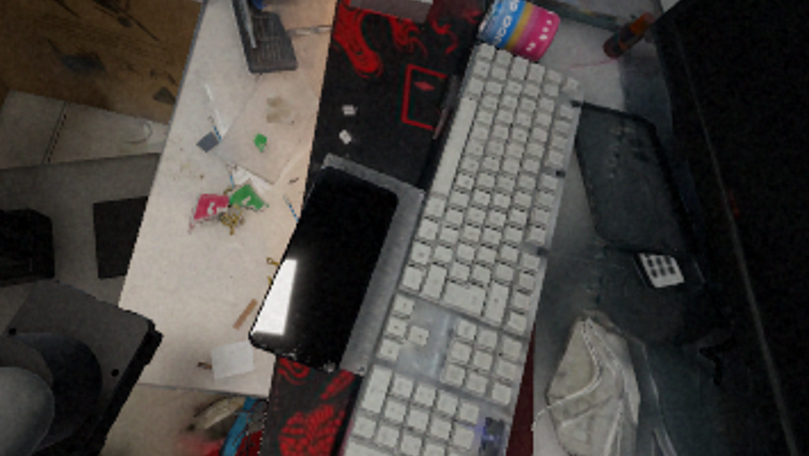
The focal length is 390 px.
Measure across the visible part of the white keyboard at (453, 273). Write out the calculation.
Physical size ≈ 13.1 cm
Edges: (403, 261), (540, 296)
Size in the image = √((540 - 403)² + (296 - 261)²) = 141 px
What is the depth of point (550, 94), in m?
0.414
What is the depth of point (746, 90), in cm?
32.3
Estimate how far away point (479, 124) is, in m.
0.400
